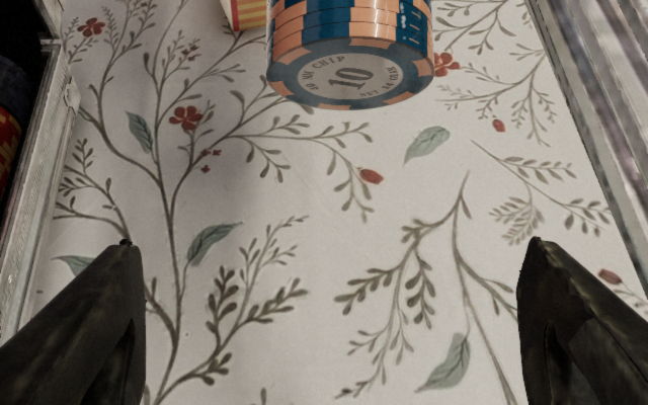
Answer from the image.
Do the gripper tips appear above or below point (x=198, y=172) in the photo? The gripper tips appear below point (x=198, y=172) in the photo.
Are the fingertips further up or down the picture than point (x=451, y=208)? In the picture, the fingertips appear further down.
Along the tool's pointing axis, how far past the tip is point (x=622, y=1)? Around 28.1 cm forward.
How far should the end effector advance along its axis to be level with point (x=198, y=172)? I'd say 13.7 cm.
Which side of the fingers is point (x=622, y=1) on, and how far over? Just about 17.5 cm to the right.
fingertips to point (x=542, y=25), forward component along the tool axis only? 27.6 cm.
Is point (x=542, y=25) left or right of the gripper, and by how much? For point (x=542, y=25): 12.9 cm to the right.
